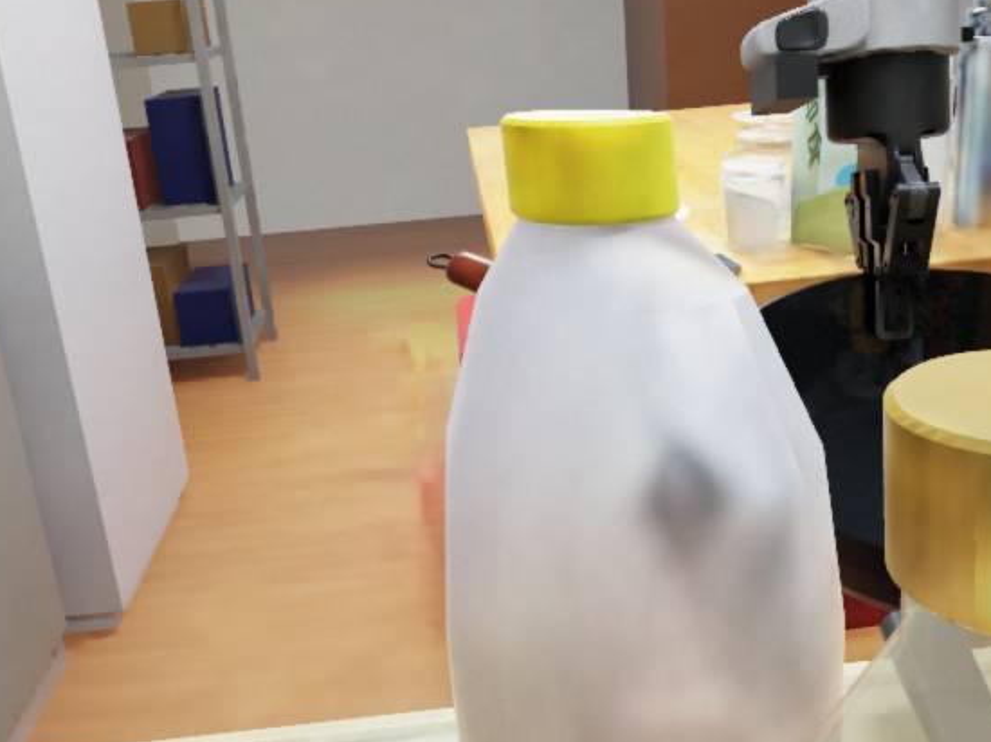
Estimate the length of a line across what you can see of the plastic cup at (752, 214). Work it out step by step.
True size ≈ 11.6 cm
Opposite edges: (752, 157), (752, 248)
Size in pixels = 248 − 157 = 91 px
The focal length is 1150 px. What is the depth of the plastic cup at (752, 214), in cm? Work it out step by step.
Distance from the camera = focal length × true size / size in pixels = 1150 × 11.6 / 91 = 146.6 cm
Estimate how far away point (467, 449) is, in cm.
22.4
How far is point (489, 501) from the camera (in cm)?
21.5
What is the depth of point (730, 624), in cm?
20.9
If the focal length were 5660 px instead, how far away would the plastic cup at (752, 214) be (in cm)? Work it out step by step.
Distance from the camera = focal length × true size / size in pixels = 5660 × 11.6 / 91 = 721.5 cm
